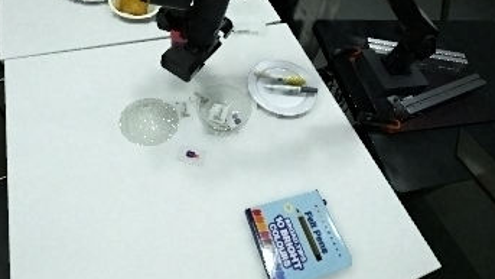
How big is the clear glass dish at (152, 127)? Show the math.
Actual size ~ 12.9 cm
Opposite edges: (118, 122), (178, 122)
Apparent size = 178 - 118 = 60 px
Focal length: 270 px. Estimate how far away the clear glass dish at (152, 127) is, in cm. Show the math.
Distance from the camera = focal length * actual size / apparent size = 270 * 12.9 / 60 = 58.0 cm
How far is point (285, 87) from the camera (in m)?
0.685
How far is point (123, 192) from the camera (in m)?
0.527
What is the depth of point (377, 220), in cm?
57.4
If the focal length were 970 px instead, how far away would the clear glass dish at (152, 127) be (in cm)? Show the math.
Distance from the camera = focal length * actual size / apparent size = 970 * 12.9 / 60 = 208.6 cm
